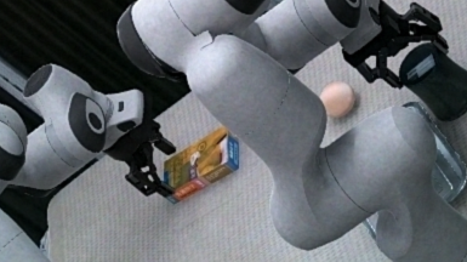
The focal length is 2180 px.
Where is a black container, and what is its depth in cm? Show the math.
Pixel: (423, 75)
Opposite edges: (420, 99), (456, 63)
Apparent span = √((456 − 420)² + (99 − 63)²) = 51 px
True span ≈ 7.9 cm
Distance from the camera = focal length × true span / apparent span = 2180 × 7.9 / 51 = 337.7 cm
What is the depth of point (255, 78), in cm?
278.1
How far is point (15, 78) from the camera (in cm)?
434.1
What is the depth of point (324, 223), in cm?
290.6
